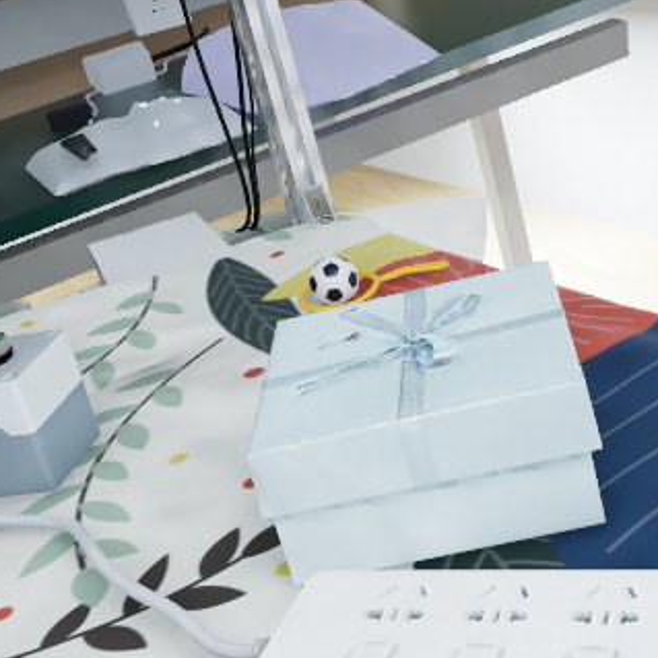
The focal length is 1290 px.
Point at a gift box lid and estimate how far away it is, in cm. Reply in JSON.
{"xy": [430, 401], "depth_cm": 56.4}
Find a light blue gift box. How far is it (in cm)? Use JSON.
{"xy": [366, 520], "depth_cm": 57.4}
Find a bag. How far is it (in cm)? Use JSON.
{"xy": [155, 124], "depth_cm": 142.7}
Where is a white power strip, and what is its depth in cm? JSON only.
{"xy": [508, 654], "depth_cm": 46.1}
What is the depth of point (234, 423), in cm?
76.4
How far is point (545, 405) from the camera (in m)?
0.550
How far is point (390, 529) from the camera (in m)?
0.575
